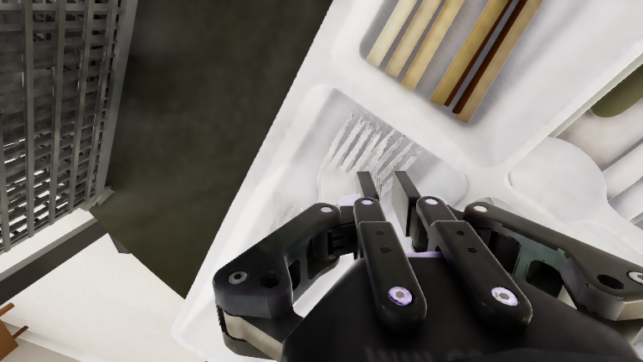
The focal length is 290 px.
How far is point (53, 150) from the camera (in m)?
0.176
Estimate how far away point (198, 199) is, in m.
0.242
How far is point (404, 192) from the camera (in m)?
0.141
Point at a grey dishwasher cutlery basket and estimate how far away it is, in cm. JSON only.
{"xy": [32, 90], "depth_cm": 14.2}
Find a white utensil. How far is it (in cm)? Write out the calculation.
Position in the image: (574, 188)
Edge pixels: (568, 223), (602, 174)
Apparent size = √((602 - 568)² + (223 - 174)²) = 60 px
Physical size ≈ 2.7 cm
Depth = focal length · physical size / apparent size = 290 · 2.7 / 60 = 13.1 cm
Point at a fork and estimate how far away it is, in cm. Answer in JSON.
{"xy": [337, 184], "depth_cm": 19.3}
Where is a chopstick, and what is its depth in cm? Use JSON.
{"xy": [404, 49], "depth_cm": 14.5}
